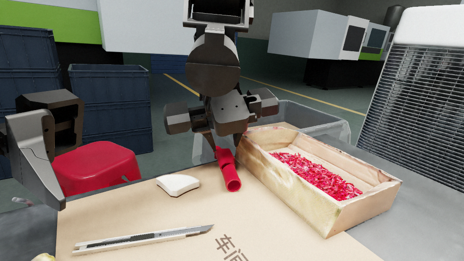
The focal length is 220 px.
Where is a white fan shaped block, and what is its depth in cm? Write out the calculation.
Pixel: (180, 182)
Endpoints: (157, 186), (199, 186)
Size in pixels = 199 - 157 = 42 px
Actual size ≈ 6.9 cm
Distance = focal length · actual size / size in pixels = 220 · 6.9 / 42 = 36.1 cm
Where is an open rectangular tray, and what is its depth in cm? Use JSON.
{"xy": [322, 215], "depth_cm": 28.8}
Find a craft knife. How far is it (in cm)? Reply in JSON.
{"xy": [182, 230], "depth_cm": 27.5}
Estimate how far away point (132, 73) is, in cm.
170.0
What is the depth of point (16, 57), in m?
1.325
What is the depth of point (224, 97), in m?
0.303
